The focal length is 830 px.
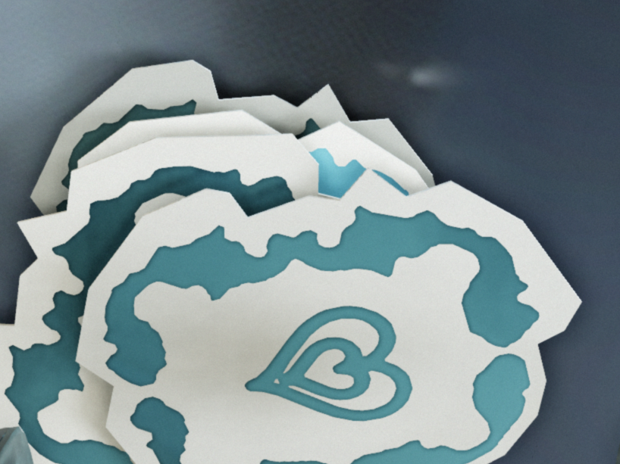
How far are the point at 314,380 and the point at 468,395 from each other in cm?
2.1

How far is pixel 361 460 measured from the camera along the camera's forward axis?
4.64 inches

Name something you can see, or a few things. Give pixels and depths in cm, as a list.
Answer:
- emblem tag [336,380]: 11.1 cm

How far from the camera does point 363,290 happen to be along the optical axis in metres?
0.10

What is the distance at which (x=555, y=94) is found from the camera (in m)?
0.10

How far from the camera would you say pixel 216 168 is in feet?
0.32

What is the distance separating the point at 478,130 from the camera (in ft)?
0.34

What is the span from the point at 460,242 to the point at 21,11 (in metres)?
0.06

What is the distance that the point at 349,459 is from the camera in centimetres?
11.8

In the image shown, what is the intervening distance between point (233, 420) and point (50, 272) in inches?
1.25

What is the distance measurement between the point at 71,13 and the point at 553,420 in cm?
9.0

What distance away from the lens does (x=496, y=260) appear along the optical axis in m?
0.10

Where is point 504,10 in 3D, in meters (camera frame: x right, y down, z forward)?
(0.022, -0.026, 0.096)

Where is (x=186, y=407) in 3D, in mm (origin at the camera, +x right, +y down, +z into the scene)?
(-17, 24, 113)

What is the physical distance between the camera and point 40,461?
0.12m
